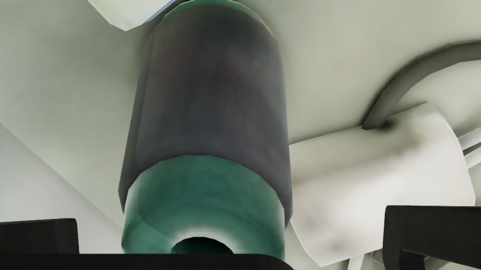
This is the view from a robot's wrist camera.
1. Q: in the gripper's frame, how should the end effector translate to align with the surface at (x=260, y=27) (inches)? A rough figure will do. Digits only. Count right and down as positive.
0, -2
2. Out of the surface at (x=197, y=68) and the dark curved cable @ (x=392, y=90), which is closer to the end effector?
surface at (x=197, y=68)
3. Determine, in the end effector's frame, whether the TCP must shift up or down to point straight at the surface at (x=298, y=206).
down
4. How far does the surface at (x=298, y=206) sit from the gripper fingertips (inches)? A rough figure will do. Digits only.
3
